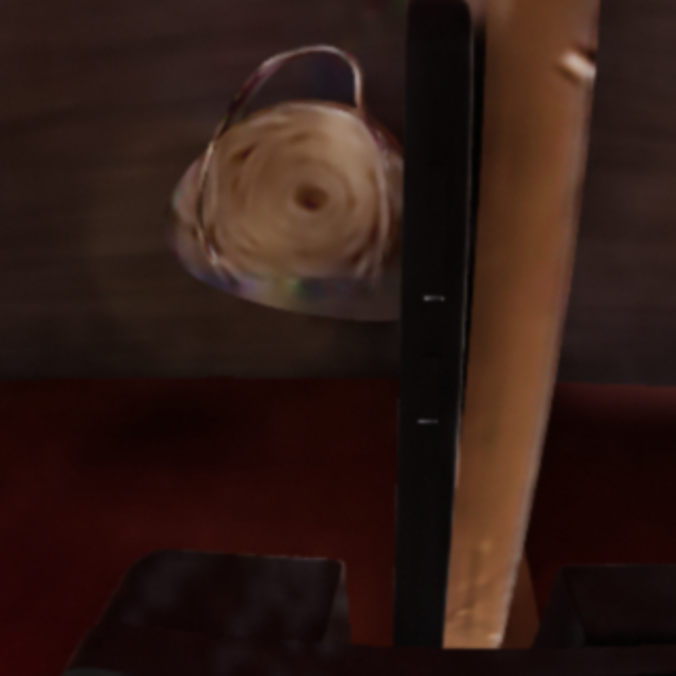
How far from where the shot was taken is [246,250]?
0.262 meters

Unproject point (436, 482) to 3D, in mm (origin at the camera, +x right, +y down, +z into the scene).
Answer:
(17, 25, 108)

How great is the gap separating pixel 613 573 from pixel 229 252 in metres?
0.232

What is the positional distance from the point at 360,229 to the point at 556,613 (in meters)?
0.215

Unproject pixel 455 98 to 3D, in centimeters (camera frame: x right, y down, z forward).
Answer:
(1.8, -3.8, 9.4)

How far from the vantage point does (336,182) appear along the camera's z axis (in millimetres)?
247

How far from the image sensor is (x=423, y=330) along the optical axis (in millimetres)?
103

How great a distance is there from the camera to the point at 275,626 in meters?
0.044

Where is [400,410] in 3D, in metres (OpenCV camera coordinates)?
(0.011, 0.012, 0.107)

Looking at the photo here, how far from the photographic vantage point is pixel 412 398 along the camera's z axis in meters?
0.105

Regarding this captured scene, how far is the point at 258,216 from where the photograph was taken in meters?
0.256

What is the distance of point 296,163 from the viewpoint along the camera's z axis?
245 mm

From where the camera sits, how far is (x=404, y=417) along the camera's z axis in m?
0.106

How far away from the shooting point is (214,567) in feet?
0.169
